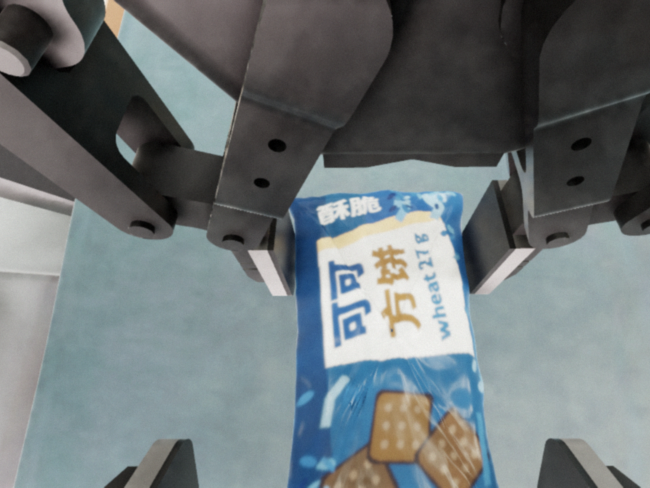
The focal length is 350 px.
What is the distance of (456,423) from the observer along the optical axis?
89 mm

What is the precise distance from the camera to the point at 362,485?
8.4 centimetres

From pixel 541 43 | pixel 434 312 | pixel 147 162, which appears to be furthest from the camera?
pixel 434 312

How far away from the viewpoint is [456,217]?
12.4 centimetres

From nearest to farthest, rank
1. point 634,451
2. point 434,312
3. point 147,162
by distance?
1. point 147,162
2. point 434,312
3. point 634,451

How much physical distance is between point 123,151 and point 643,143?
27.0 cm

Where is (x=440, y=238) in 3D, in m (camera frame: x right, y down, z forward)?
(0.039, -0.002, 0.115)

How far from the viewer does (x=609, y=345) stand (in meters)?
0.208

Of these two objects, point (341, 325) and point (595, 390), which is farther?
point (595, 390)

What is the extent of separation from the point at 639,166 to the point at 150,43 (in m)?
0.291

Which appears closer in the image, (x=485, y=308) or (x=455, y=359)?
(x=455, y=359)

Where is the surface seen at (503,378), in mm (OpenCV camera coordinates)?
(111, 84, 209)

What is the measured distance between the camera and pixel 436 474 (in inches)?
3.30

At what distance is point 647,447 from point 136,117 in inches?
12.02

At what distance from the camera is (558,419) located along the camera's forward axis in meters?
0.204

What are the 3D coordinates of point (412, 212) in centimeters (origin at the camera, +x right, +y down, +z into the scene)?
(3.1, -1.1, 12.1)

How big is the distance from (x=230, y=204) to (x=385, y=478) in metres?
0.075

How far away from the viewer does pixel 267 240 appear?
0.298ft

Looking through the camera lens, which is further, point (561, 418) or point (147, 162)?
point (561, 418)

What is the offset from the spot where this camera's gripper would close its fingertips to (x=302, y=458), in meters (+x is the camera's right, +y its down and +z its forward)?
(-0.017, 0.002, 0.000)

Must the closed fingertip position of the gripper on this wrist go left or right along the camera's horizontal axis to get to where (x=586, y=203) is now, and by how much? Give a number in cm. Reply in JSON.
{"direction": "right", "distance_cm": 3.5}

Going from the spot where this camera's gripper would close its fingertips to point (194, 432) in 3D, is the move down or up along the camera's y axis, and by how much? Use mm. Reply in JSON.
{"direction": "down", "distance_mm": 61}

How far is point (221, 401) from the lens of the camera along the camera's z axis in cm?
21.8

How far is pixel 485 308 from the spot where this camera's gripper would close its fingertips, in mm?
155

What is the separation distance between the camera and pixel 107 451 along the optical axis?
21.8 centimetres

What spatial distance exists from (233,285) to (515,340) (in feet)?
0.597

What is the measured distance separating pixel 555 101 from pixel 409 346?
0.244 feet
